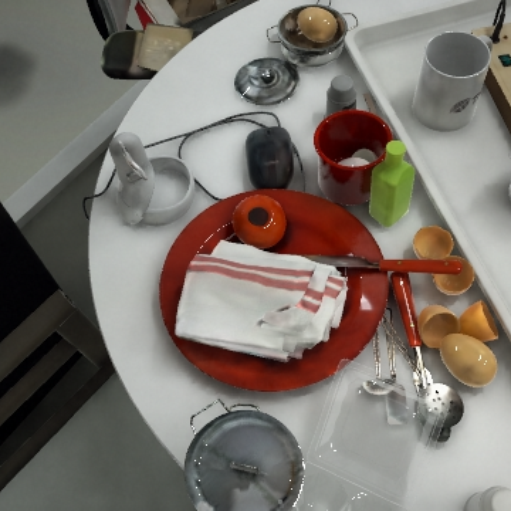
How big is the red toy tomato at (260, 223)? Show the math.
Physical span ≈ 6.3 cm
Opposite edges: (240, 203), (278, 241)
Span in the image = sqrt((278 - 240)^2 + (241 - 203)^2) = 54 px
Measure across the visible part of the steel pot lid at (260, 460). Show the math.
Physical span ≈ 10.2 cm
Opposite edges: (186, 460), (303, 460)
Span in the image = 303 - 186 = 117 px
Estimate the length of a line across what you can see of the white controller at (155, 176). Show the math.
Physical span ≈ 9.3 cm
Opposite edges: (118, 182), (192, 171)
Span in the image = sqrt((192 - 118)^2 + (182 - 171)^2) = 75 px
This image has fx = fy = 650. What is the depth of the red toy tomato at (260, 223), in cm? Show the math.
Depth = focal length * physical span / span in the image = 650 * 6.3 / 54 = 75.8 cm
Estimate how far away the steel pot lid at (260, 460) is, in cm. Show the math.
Depth = focal length * physical span / span in the image = 650 * 10.2 / 117 = 56.7 cm
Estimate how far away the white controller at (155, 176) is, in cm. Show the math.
Depth = focal length * physical span / span in the image = 650 * 9.3 / 75 = 80.6 cm
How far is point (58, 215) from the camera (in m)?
1.735
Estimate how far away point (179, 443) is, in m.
0.673
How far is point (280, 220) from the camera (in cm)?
75.5
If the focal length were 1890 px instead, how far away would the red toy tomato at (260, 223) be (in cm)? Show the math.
Depth = focal length * physical span / span in the image = 1890 * 6.3 / 54 = 220.5 cm
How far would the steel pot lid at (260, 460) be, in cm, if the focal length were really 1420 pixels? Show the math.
Depth = focal length * physical span / span in the image = 1420 * 10.2 / 117 = 123.8 cm
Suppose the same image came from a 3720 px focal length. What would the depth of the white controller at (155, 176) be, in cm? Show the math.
Depth = focal length * physical span / span in the image = 3720 * 9.3 / 75 = 461.3 cm
